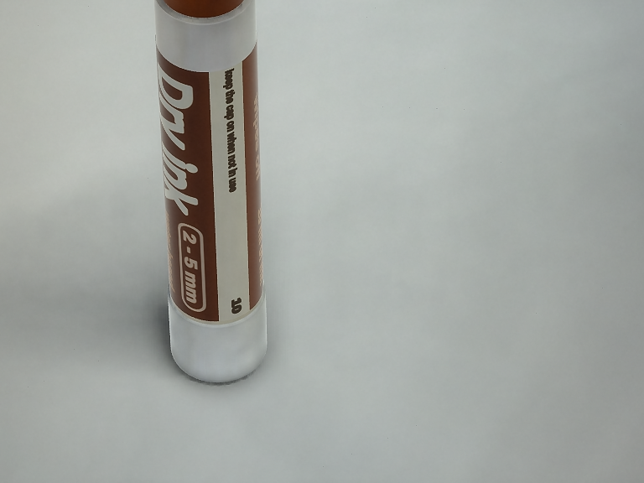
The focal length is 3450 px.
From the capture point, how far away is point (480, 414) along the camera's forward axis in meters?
0.63

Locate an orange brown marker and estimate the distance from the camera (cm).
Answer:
(203, 228), 60.6 cm

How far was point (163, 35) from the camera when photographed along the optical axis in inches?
22.65

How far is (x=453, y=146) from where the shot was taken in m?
0.68

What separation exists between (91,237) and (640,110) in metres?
0.11

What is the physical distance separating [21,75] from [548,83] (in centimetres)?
10.6

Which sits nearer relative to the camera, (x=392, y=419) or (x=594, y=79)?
(x=392, y=419)

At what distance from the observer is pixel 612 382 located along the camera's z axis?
0.64m

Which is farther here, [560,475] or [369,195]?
[369,195]

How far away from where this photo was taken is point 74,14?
0.70 m

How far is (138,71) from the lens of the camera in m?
0.69

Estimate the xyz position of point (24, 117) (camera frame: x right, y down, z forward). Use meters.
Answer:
(-0.059, -0.025, 0.683)

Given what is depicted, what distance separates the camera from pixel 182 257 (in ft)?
2.02

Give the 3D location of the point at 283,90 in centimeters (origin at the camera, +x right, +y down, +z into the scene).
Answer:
(-0.8, -3.0, 68.8)

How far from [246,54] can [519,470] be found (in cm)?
9.8

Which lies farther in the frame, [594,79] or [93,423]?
[594,79]

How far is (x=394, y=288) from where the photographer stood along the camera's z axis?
653 millimetres

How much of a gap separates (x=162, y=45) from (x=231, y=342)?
0.07 meters
